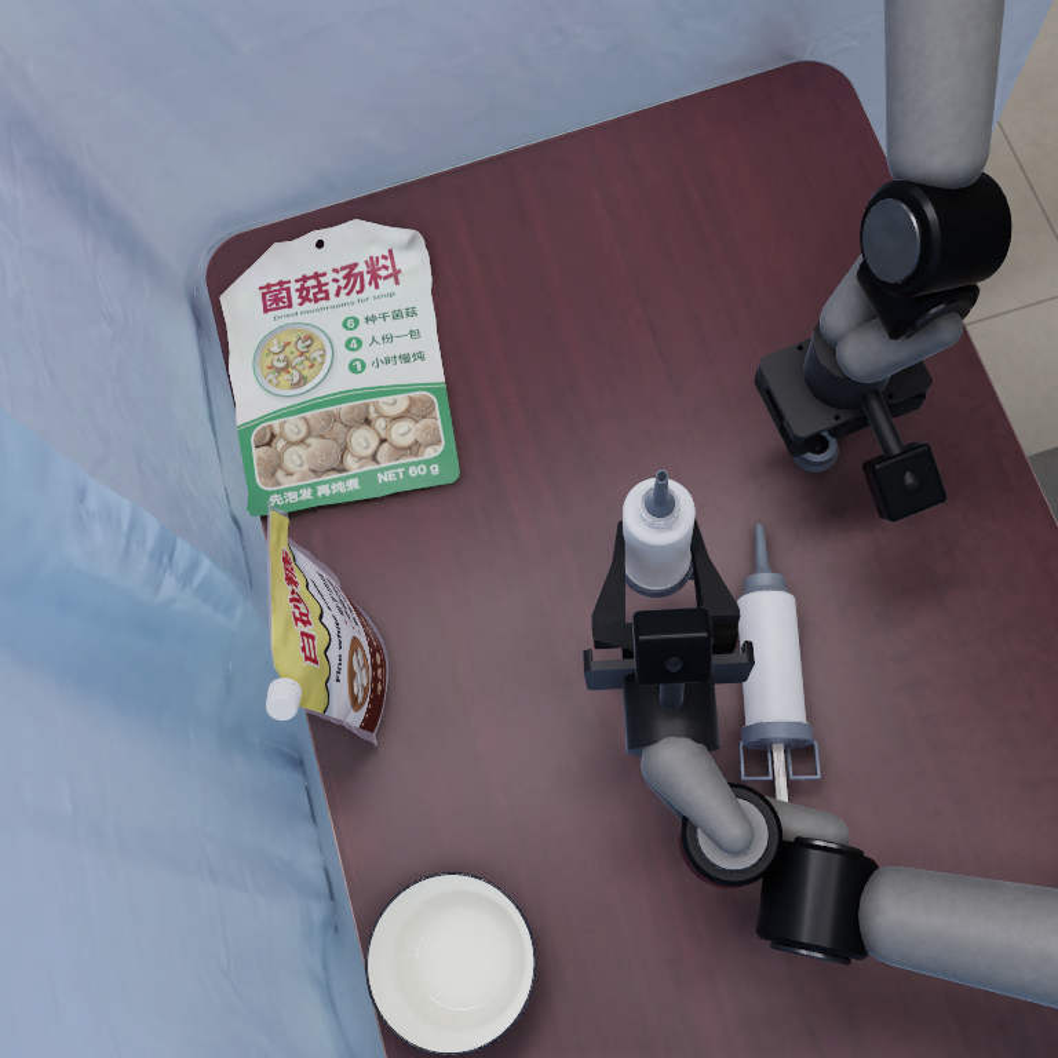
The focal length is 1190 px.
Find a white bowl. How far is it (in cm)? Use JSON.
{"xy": [455, 927], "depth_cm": 87.4}
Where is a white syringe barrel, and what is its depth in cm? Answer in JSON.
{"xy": [657, 564], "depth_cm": 75.3}
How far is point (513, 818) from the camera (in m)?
0.90
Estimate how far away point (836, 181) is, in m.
1.04
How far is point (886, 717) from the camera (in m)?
0.90
